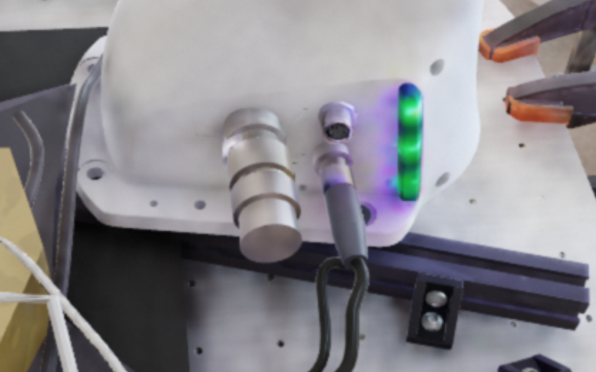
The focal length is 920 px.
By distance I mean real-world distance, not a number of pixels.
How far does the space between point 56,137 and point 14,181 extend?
3.59 inches

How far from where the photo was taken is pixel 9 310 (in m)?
0.344

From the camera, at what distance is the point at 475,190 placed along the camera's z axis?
0.526 metres

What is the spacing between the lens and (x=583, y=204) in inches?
20.68

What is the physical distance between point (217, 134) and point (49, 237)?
93mm

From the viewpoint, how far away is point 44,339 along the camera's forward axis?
37.7cm

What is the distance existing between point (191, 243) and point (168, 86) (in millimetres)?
97

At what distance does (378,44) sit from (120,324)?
0.178m

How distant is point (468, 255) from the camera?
46.0 cm

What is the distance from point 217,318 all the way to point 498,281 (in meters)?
0.141

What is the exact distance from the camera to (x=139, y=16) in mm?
441

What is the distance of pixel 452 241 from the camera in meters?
0.465

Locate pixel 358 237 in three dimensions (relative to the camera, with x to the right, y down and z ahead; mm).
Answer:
(26, 22, 396)

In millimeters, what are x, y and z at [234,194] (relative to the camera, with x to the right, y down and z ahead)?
(-27, 4, 391)

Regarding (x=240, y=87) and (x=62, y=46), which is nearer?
(x=240, y=87)

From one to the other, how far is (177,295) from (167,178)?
0.058 metres

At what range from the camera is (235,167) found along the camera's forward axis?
0.398 meters

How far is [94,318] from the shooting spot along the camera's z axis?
437mm

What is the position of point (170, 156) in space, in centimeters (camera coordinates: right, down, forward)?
(-6.1, -1.4, 44.2)
